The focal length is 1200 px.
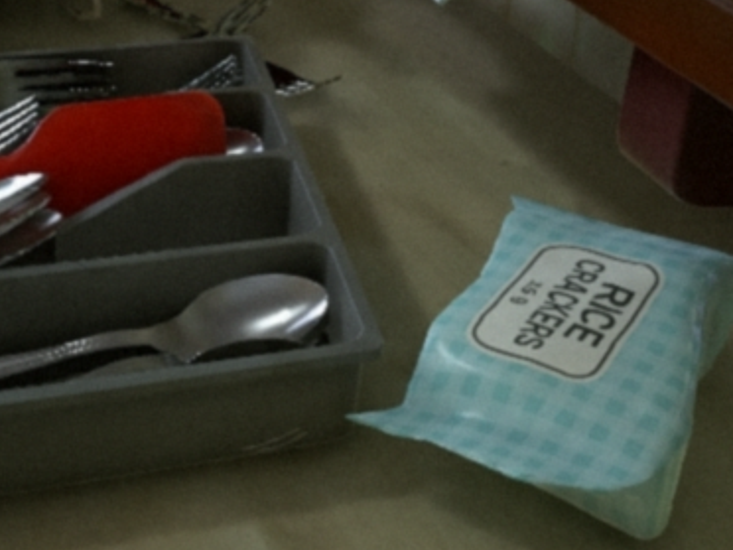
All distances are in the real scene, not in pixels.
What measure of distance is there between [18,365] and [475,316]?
0.156 metres

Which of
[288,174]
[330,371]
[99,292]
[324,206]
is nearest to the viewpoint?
[330,371]

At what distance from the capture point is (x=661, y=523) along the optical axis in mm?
362

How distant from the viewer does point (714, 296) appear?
15.68 inches

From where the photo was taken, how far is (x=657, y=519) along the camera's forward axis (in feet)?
1.166

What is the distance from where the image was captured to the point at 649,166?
1.411ft

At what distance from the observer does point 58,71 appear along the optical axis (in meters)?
0.567

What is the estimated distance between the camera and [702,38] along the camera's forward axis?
36.2cm

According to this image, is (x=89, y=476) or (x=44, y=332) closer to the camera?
(x=89, y=476)

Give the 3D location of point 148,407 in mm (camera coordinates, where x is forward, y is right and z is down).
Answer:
(377, -67, 41)

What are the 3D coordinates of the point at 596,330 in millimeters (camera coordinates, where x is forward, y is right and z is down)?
(375, 72, 17)

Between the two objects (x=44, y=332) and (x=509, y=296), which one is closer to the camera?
(x=509, y=296)

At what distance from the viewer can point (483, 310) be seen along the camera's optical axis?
1.266ft

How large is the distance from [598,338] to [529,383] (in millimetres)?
29

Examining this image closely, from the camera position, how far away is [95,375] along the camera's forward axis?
0.406 meters

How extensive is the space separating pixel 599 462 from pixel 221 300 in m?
0.154

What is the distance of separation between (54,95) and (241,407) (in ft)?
0.769
